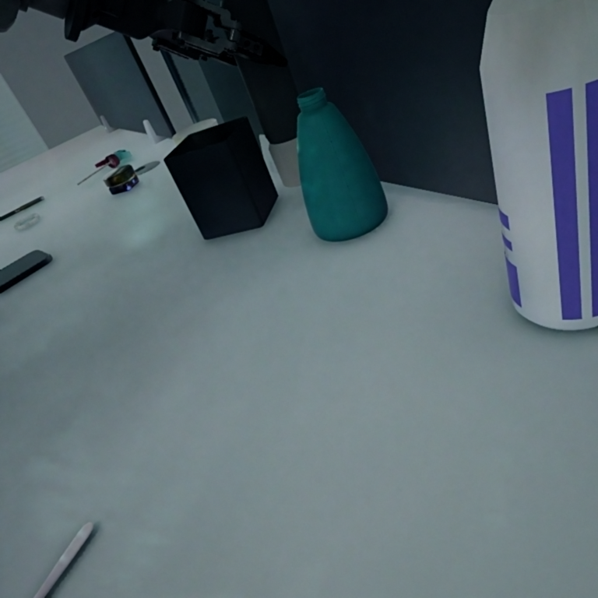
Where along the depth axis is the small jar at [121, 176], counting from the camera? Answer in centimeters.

94.4 cm

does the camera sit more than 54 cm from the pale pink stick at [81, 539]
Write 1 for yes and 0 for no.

0

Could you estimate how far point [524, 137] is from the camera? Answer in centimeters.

24.9 cm

